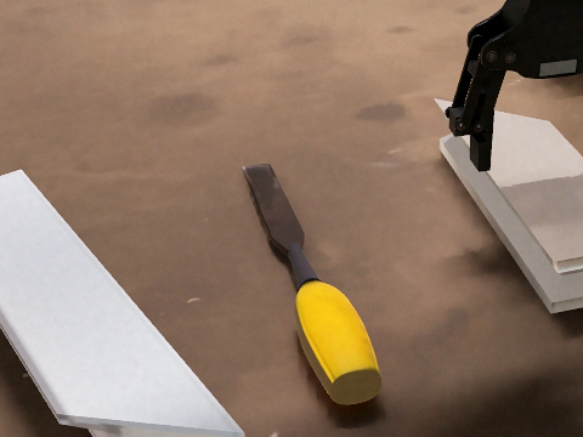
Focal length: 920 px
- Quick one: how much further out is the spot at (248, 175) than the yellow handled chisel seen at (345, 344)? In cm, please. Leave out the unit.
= 17.8
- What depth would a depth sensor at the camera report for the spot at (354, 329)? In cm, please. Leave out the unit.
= 44.5
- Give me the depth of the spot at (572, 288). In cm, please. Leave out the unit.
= 48.0
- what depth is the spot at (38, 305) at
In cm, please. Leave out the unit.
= 45.6
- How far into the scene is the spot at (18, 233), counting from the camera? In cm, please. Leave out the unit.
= 51.2
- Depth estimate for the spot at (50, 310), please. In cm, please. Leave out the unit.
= 45.2
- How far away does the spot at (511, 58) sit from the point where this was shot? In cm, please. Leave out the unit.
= 47.5
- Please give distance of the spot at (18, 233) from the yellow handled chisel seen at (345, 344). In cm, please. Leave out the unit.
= 20.0
